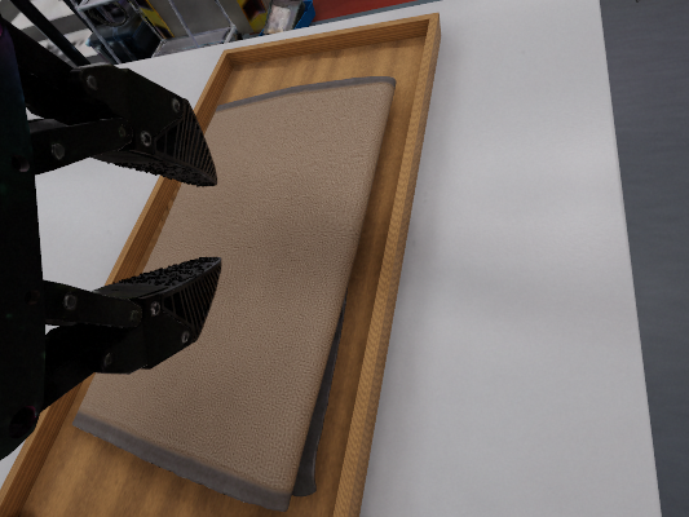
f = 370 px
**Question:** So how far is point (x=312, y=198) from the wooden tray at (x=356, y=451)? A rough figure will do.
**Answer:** Estimated: 18 centimetres.

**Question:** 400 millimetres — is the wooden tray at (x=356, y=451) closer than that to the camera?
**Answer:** Yes.

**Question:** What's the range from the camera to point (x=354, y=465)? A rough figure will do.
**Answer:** It's about 21 centimetres away.

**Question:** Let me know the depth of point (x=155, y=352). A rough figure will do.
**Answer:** It's about 13 centimetres away.

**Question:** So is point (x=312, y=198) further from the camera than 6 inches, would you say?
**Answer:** Yes.

